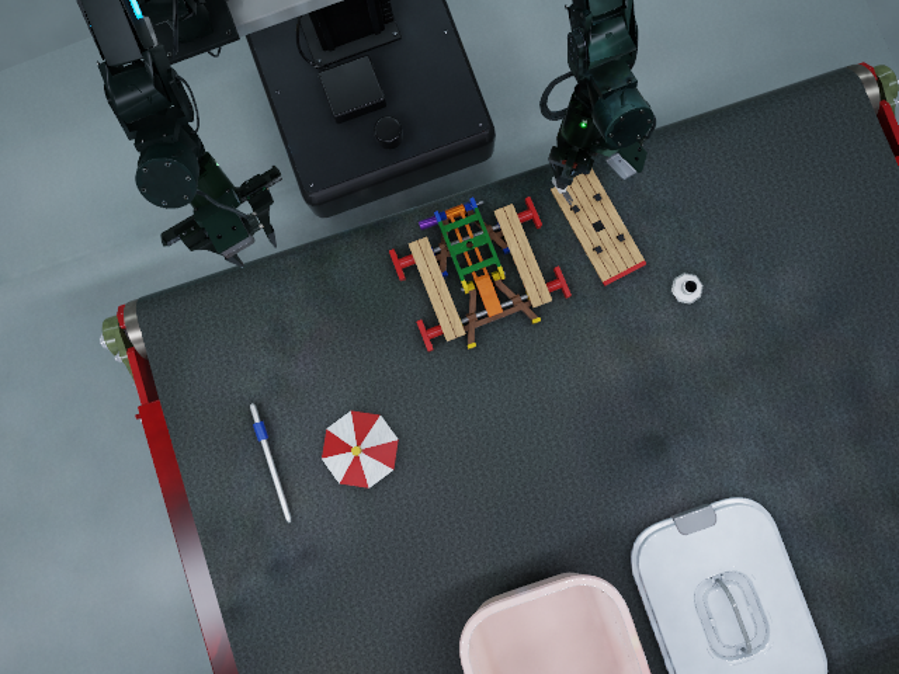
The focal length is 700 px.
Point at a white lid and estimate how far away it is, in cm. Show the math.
Pixel: (708, 594)
Edges: (653, 629), (796, 577)
Size in pixels = √((796 - 653)² + (629 - 577)²) = 152 px
True size ≈ 22.4 cm
Distance = focal length × true size / size in pixels = 700 × 22.4 / 152 = 103.2 cm
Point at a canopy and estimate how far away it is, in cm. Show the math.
Pixel: (356, 440)
Edges: (324, 443), (396, 454)
Size in pixels = √((396 - 324)² + (454 - 443)²) = 73 px
True size ≈ 11.1 cm
Distance = focal length × true size / size in pixels = 700 × 11.1 / 73 = 106.4 cm
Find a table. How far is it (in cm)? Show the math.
Pixel: (586, 190)
Edges: (578, 238), (619, 215)
Size in pixels = √((619 - 578)² + (238 - 215)²) = 47 px
True size ≈ 7.5 cm
Distance = focal length × true size / size in pixels = 700 × 7.5 / 47 = 111.7 cm
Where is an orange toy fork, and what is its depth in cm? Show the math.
Pixel: (486, 289)
Edges: (481, 276), (496, 314)
Size in pixels = √((496 - 481)² + (314 - 276)²) = 41 px
True size ≈ 6.2 cm
Distance = focal length × true size / size in pixels = 700 × 6.2 / 41 = 105.9 cm
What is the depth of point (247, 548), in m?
1.065
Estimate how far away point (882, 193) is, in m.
1.099
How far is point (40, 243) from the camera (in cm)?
193.6
